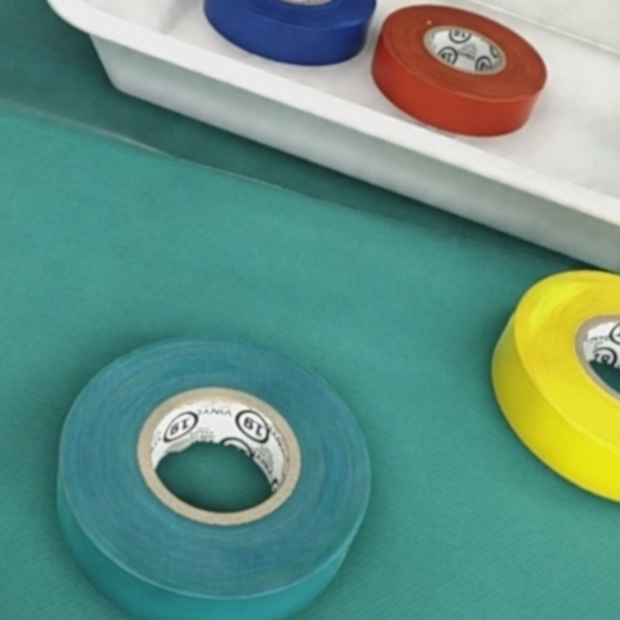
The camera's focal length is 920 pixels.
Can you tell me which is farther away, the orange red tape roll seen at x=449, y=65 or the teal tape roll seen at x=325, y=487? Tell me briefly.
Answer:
Looks like the orange red tape roll.
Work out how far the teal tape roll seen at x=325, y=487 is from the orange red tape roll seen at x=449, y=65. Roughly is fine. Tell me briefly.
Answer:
approx 9 in
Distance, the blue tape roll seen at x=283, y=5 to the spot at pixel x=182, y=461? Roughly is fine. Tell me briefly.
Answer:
Looks like 9 in.
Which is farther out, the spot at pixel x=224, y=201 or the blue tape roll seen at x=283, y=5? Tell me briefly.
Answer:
the blue tape roll seen at x=283, y=5
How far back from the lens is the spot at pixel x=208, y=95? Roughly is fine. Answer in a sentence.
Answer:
The spot at pixel x=208, y=95 sits about 13 in away.
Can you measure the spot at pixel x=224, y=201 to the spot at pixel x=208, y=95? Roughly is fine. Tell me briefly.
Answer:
About 2 in apart.
